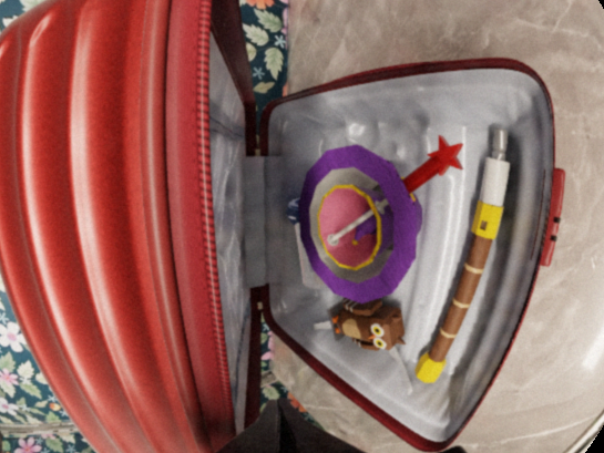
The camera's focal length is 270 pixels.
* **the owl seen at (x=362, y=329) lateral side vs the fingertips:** Right.
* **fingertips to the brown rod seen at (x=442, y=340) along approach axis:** 5.9 inches.
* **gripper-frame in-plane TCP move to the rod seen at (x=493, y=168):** 8.6 inches to the right, 5.7 inches up.
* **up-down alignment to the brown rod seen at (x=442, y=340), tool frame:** 2.1 inches down.
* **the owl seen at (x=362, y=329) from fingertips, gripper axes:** 5.0 inches to the right, 2.1 inches down, 8.9 inches forward.
